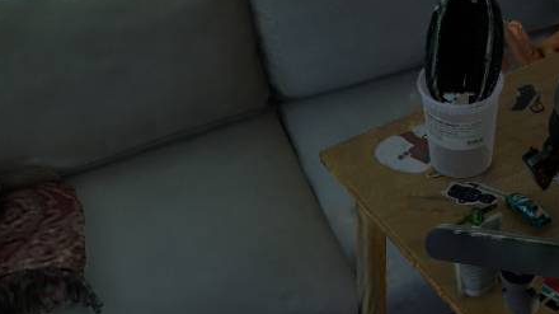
Prompt: Which sits further from the lens, the spot at pixel column 75, row 235 or the spot at pixel column 466, row 139?
Response: spot at pixel column 75, row 235

Prompt: How far does the camera sit from the spot at pixel column 459, row 146? (in m) Leave out the unit.
Response: 2.20

Prompt: Estimate how far from the lens the black case seen at column 459, row 26 is. (in m) Leave out the unit.
Response: 2.20

Prompt: Tell me: the spot at pixel column 496, row 309 or the spot at pixel column 532, row 303, which is nearer the camera?
Response: spot at pixel column 532, row 303

Prompt: Estimate the camera's range to the spot at pixel column 525, row 108. (in m) Leave out the unit.
Response: 2.35

Prompt: depth of the spot at pixel column 463, row 6
(in m) Leave out the unit.
Response: 2.21

